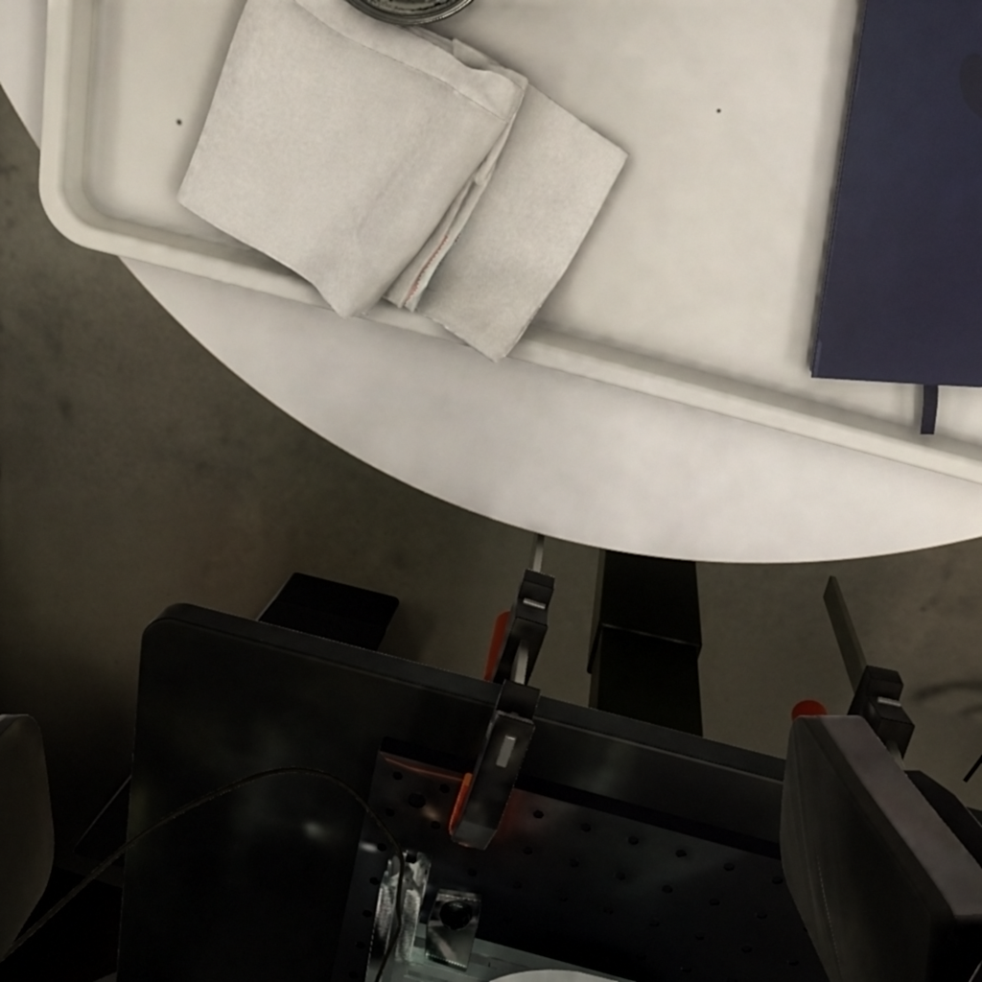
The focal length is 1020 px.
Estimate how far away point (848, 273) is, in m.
0.53
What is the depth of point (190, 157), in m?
0.57
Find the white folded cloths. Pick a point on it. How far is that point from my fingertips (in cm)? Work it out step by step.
Where the fingertips would meet: at (422, 728), depth ≈ 12.9 cm
White folded cloths: at (359, 210), depth ≈ 54.5 cm
Forward = object depth - fingertip depth = 54.5 - 12.9 = 41.6 cm
Right of the fingertips ≈ -6.2 cm
Down from the fingertips ≈ -18.1 cm
Straight-line distance = √(forward² + right² + down²) = √(41.6² + (-6.2)² + (-18.1)²) = 45.8 cm
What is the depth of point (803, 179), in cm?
53.1
